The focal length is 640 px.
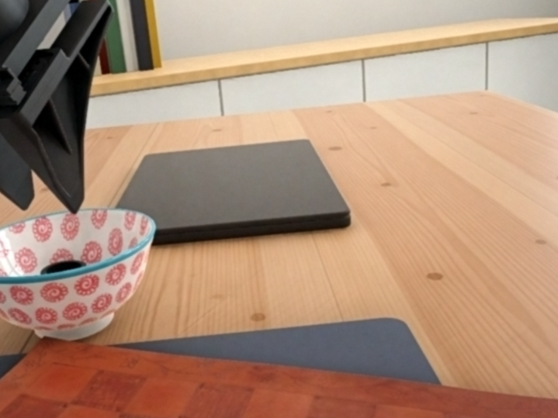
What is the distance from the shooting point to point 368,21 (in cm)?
216.3

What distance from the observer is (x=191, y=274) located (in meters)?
0.47

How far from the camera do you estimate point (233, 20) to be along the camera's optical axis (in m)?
1.97

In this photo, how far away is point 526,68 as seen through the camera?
1.92 meters

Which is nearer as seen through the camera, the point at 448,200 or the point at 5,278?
the point at 5,278

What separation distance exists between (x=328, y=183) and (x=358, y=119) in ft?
1.31

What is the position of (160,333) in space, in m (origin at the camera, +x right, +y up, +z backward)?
(-0.073, -0.076, -0.392)

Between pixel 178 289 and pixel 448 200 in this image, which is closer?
pixel 178 289

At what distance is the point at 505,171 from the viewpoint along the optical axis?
0.67 metres

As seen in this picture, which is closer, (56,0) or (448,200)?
(56,0)

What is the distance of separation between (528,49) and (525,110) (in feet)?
3.50

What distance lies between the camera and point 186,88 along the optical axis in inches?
59.82

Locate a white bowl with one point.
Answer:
(32, 303)

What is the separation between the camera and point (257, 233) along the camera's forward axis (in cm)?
53.8

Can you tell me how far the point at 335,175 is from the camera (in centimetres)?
70.4

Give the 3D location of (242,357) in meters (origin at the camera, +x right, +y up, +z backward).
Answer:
(-0.020, -0.082, -0.355)

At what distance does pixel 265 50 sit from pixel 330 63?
0.33m

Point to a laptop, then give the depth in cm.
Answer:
[206,185], 64.9 cm

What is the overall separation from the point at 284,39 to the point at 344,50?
448 mm
